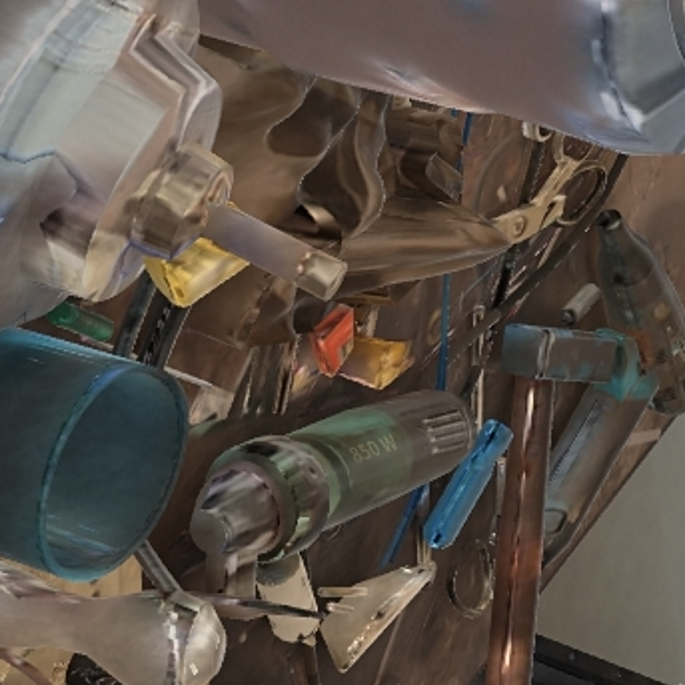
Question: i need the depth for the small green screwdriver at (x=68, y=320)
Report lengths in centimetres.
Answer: Roughly 195 cm.

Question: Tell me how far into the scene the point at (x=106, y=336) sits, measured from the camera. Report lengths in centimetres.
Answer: Roughly 199 cm.

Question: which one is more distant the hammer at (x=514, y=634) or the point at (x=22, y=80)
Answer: The hammer at (x=514, y=634).

